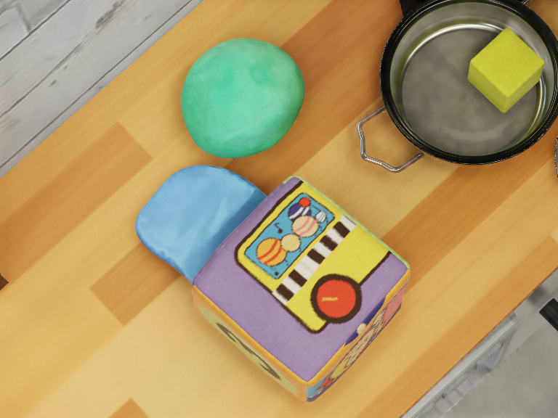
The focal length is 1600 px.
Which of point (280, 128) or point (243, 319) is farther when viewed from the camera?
point (280, 128)

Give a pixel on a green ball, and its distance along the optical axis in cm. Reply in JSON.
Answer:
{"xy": [258, 101], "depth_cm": 84.3}

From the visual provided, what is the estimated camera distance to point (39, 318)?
874mm

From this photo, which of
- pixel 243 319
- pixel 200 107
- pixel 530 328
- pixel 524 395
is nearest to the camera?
pixel 243 319

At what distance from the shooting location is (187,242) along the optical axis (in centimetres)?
87.0

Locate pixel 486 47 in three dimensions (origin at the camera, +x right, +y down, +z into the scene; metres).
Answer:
(0.112, -0.087, 0.867)

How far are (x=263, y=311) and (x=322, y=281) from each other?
1.29 inches

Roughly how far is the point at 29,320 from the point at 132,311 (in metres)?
0.057

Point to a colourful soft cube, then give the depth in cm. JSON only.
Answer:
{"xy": [273, 247], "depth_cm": 79.1}

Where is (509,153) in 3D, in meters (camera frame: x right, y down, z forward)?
(0.123, -0.030, 0.854)

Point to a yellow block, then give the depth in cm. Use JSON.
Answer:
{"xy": [514, 74], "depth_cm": 86.2}

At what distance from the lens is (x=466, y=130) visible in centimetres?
88.7

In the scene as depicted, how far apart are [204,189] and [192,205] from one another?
11mm

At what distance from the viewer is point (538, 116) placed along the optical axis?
0.887 meters

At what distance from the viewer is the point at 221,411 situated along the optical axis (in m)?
0.856

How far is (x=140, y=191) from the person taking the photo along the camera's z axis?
890 mm

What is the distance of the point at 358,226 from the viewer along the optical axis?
79.3 cm

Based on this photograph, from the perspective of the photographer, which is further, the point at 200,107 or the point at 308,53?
the point at 308,53

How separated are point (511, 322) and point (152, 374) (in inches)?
9.31

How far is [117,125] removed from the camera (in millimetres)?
900
